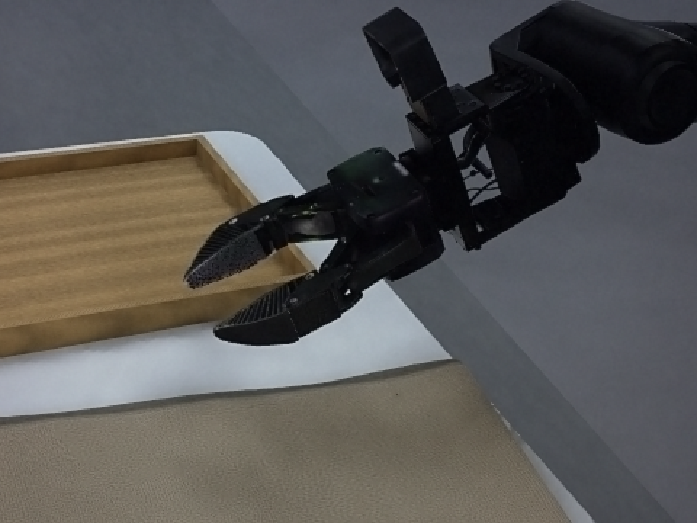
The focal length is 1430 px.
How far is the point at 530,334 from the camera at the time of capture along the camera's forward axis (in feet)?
8.42

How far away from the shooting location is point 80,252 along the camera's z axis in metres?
1.14

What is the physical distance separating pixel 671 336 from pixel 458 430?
1707mm

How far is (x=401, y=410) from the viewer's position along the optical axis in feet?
3.28

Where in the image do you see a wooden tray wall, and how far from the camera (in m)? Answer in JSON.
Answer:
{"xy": [132, 321], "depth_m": 1.056}

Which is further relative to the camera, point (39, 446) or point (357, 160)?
point (357, 160)

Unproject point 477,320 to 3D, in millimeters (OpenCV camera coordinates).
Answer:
(233, 107, 2591)

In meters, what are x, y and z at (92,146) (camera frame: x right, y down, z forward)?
(-0.237, -0.107, 1.324)

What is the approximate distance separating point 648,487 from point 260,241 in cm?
139.1

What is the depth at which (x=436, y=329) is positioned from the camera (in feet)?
8.38

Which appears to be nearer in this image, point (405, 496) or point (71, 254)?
point (405, 496)

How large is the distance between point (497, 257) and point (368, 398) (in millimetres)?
1810

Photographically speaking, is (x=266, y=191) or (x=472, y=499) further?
(x=266, y=191)

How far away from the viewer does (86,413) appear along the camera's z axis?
0.96 meters

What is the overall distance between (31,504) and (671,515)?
148.7cm

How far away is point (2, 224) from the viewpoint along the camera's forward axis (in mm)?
1168

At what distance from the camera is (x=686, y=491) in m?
2.22

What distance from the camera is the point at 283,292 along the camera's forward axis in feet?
3.01
